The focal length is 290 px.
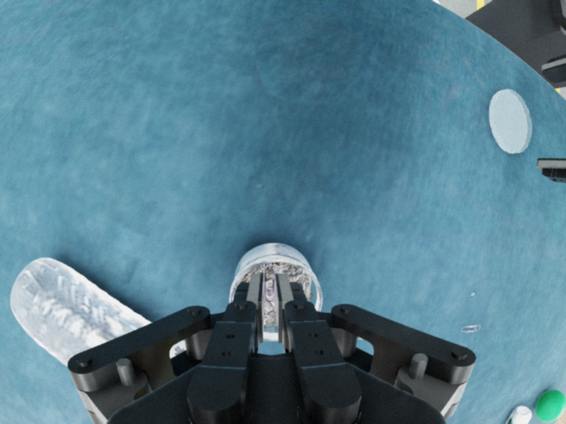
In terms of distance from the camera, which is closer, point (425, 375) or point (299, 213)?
point (425, 375)

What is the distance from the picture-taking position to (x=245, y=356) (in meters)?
0.07

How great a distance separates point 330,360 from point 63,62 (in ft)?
0.90

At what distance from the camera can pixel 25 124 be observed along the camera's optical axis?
171mm

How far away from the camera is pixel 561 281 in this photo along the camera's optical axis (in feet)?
0.81

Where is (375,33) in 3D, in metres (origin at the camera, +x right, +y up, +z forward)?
(0.072, 0.139, 0.186)

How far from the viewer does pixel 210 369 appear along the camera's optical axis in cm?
6.0

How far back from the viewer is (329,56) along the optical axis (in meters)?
0.19

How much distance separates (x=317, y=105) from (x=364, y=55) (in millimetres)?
57

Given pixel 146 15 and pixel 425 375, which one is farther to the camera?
pixel 146 15

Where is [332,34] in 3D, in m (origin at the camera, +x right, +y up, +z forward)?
(0.037, 0.132, 0.184)

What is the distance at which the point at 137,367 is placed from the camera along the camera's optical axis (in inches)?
2.89

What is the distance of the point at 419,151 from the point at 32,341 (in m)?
0.42

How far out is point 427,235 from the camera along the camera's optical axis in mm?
214

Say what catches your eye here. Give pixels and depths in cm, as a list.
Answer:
- clear round container (264, 255): 17.6 cm
- clear round lid (509, 124): 20.5 cm

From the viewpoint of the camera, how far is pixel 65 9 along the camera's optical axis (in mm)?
158

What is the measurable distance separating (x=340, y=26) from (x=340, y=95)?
57mm

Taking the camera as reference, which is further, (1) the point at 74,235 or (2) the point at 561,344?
(2) the point at 561,344
